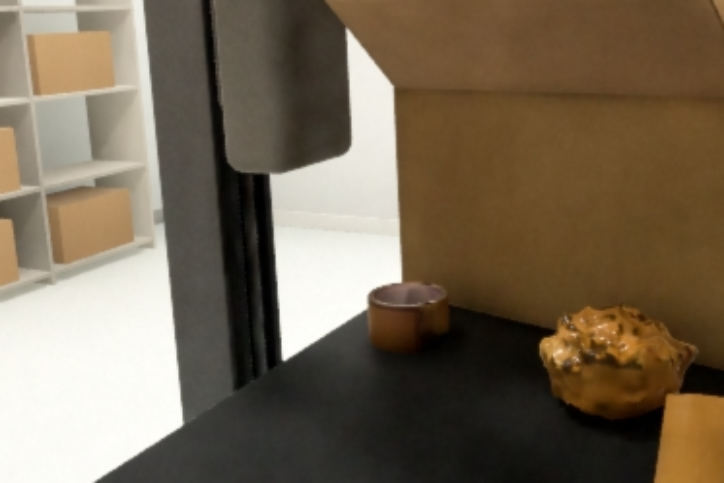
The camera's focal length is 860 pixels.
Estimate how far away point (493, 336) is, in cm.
89.2
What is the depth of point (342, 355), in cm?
85.8
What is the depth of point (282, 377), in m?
0.813
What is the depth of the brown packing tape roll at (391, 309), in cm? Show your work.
Physical span ≈ 8.0 cm
Edges: (369, 319), (448, 315)
Span in the image = √((448 - 369)² + (319 - 315)²) = 79 px
Distance from the camera = focal length × physical span / span in the image = 860 × 8.0 / 79 = 87.1 cm
